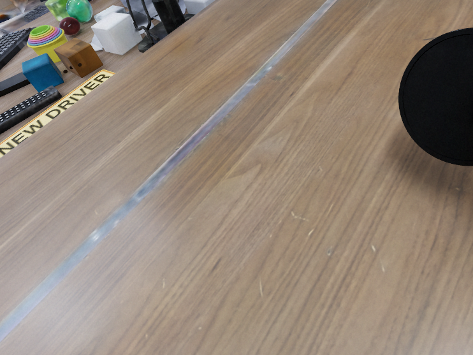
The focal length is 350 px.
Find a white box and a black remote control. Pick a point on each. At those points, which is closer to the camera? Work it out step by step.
White box: pixel (111, 34), depth ≈ 74.2 cm
Black remote control: pixel (3, 125), depth ≈ 66.1 cm
Compare the depths: 66.1 < 74.2
Closer: black remote control
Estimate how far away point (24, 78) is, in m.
0.790
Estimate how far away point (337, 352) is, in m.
0.239
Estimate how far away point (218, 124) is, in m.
0.443
